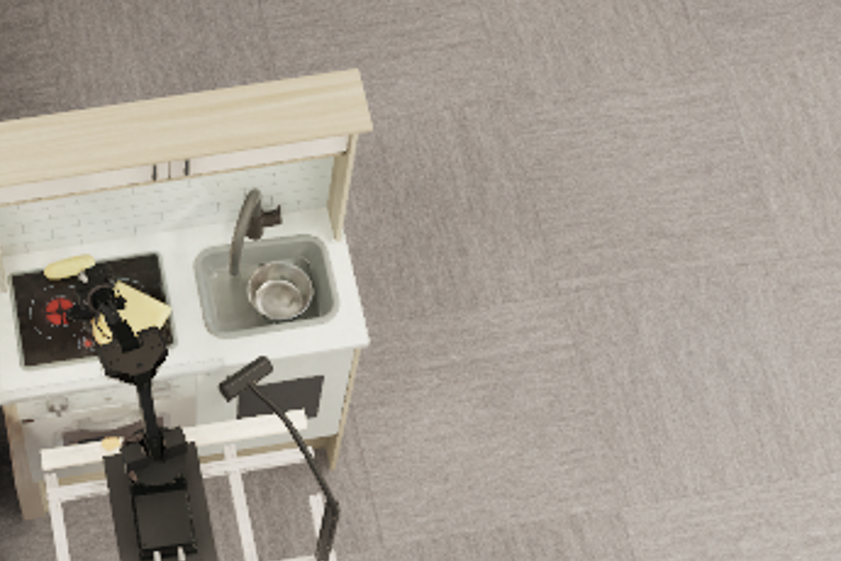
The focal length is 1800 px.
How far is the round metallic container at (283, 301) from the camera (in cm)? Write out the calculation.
Actual size ≈ 11.7 cm
Edge pixels: (256, 268), (301, 314)
Size in pixels = √((301 − 256)² + (314 − 268)²) = 64 px
Distance from the camera = focal length × actual size ÷ size in pixels = 1800 × 11.7 ÷ 64 = 329.1 cm
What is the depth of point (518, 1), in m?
4.205
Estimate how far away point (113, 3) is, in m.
4.206
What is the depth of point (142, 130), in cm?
283.2
